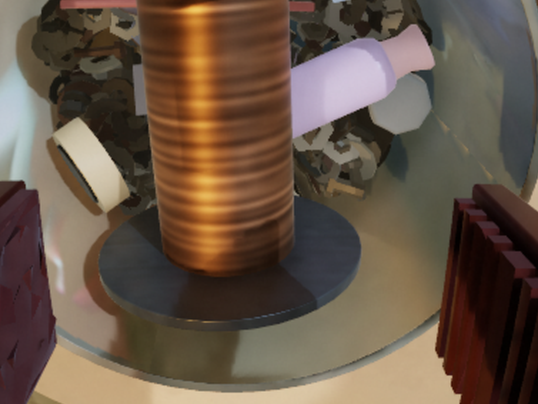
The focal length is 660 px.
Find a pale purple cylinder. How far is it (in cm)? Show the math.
Position in the image: (370, 63)
Opposite edges: (340, 45), (367, 105)
Apparent span = sqrt((367 - 340)**2 + (105 - 45)**2) = 66 px
Real span ~ 1.4 cm
Distance from the camera = focal length * real span / apparent span = 660 * 1.4 / 66 = 14.0 cm
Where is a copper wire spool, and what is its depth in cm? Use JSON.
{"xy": [220, 223], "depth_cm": 12.1}
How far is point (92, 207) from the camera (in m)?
0.16
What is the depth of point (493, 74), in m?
0.12
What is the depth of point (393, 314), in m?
0.14
